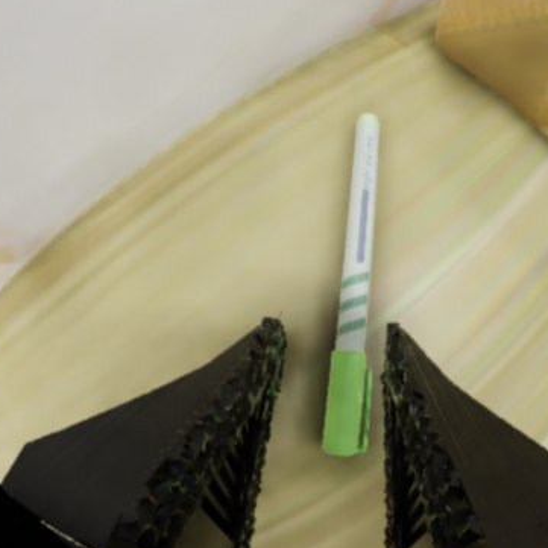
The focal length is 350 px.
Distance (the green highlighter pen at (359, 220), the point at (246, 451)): 9.0 cm
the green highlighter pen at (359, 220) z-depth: 12.8 cm
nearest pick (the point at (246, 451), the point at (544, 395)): The point at (246, 451)
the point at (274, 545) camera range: 11.7 cm
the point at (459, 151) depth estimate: 13.6 cm
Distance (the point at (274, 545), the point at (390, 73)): 23.4 cm
